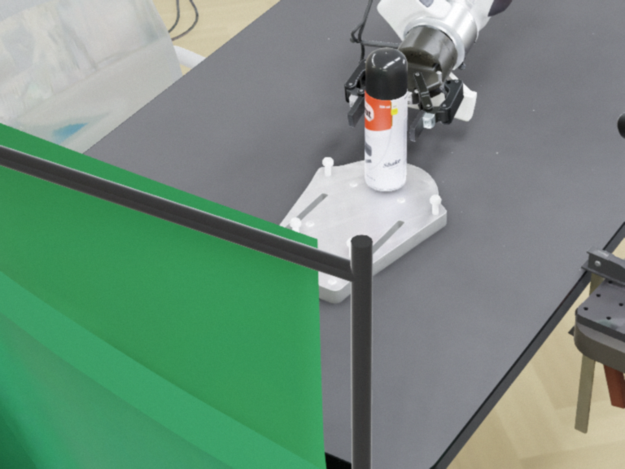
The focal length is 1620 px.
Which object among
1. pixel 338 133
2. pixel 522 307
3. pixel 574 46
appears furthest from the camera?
pixel 574 46

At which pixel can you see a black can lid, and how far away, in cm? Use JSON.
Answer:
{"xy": [387, 74], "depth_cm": 195.4}

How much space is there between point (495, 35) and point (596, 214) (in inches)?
18.33

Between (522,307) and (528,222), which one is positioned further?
(528,222)

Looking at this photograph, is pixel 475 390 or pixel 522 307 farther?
pixel 522 307

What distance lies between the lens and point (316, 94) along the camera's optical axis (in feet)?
7.515

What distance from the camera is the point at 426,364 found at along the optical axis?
182.4 cm

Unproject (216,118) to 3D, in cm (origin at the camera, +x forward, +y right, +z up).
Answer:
(224.5, -13.2, 16.1)

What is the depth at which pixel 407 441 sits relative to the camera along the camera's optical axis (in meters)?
1.725

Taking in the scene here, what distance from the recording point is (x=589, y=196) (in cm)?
208.0

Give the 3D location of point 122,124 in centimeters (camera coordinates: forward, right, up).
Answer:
(223.8, -26.2, 15.2)

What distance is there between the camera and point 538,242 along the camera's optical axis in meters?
2.004

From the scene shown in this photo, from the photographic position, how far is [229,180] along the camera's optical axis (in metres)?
2.124

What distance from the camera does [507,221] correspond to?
2.039 m

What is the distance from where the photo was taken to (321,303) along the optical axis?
191.5cm

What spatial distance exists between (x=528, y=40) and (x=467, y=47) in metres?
0.314

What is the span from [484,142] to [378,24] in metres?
0.353

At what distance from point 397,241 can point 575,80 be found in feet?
1.597
